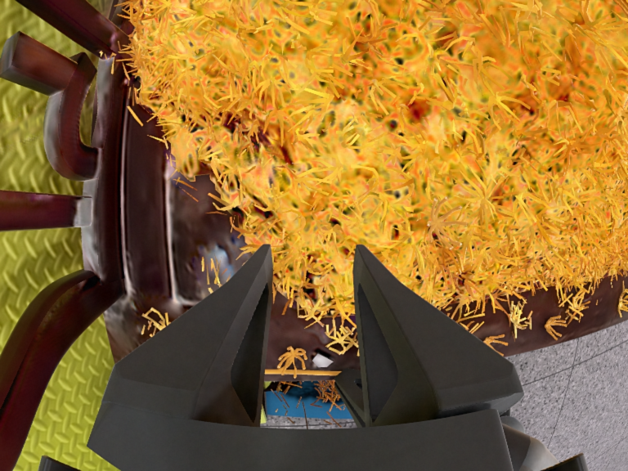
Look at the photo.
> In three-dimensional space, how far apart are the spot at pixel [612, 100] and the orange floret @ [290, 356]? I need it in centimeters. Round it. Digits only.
27
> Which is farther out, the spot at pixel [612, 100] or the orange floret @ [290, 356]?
orange floret @ [290, 356]
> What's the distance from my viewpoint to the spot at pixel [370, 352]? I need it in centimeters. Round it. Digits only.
10
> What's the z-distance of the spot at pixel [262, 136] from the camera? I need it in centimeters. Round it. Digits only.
19
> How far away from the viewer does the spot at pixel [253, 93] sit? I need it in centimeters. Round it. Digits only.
15
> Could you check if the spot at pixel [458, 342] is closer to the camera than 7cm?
Yes
